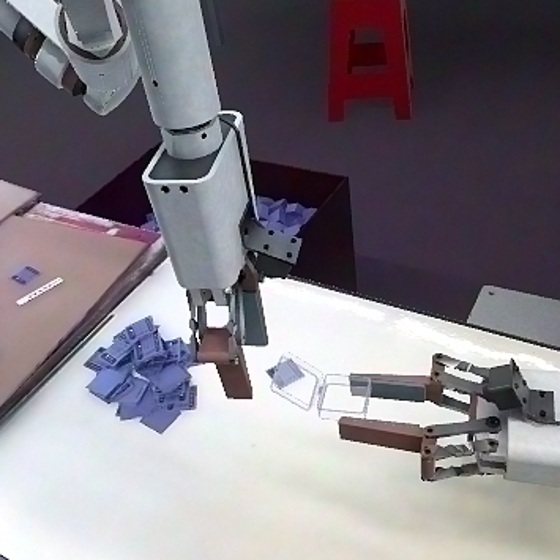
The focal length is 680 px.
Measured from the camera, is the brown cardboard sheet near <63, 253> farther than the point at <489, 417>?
yep
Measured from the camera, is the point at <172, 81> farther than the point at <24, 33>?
nope
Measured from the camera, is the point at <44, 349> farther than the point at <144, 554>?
yep
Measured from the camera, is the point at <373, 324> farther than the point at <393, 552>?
yep
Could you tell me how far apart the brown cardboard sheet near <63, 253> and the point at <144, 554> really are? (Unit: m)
approximately 0.464 m
